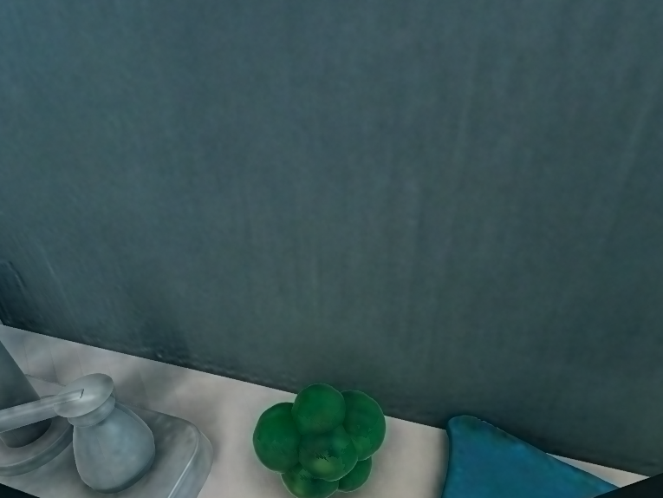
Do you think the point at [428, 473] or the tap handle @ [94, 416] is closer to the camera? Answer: Looks like the tap handle @ [94, 416].
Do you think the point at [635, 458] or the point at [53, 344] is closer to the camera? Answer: Looks like the point at [635, 458].
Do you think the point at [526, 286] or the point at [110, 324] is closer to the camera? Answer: Looks like the point at [526, 286].
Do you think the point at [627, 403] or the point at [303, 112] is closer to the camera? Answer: Looks like the point at [303, 112].
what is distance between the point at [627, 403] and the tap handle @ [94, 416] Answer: The distance is about 19.9 cm.
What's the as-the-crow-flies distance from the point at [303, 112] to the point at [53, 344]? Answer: Straight line: 22.3 cm.
